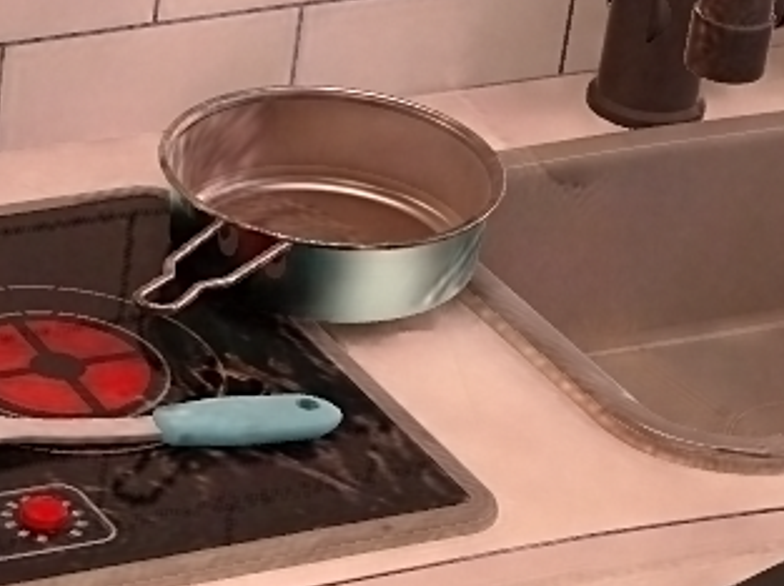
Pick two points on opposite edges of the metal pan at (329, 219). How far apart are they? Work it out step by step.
Physical size ≈ 8.9 cm
Opposite edges: (170, 197), (492, 210)
Apparent size = √((492 − 170)² + (210 − 197)²) = 322 px
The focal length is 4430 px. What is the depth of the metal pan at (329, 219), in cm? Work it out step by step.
Depth = focal length × physical size / apparent size = 4430 × 8.9 / 322 = 122.4 cm
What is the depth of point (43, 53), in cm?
131.1
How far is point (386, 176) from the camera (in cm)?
129.8
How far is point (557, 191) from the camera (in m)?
1.337
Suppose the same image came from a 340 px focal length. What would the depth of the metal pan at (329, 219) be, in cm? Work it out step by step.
Depth = focal length × physical size / apparent size = 340 × 8.9 / 322 = 9.4 cm
